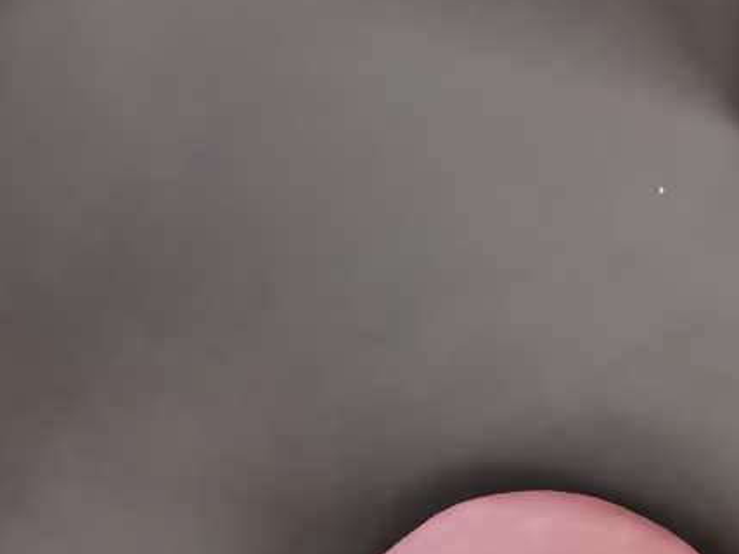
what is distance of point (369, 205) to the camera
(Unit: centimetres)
8.4 centimetres
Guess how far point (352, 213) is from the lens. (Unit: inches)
3.3 inches
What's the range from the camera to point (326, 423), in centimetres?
9.0 centimetres
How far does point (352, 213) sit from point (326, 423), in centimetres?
2.5 centimetres
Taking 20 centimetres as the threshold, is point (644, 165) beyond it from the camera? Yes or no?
no
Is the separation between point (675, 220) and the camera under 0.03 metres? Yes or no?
no
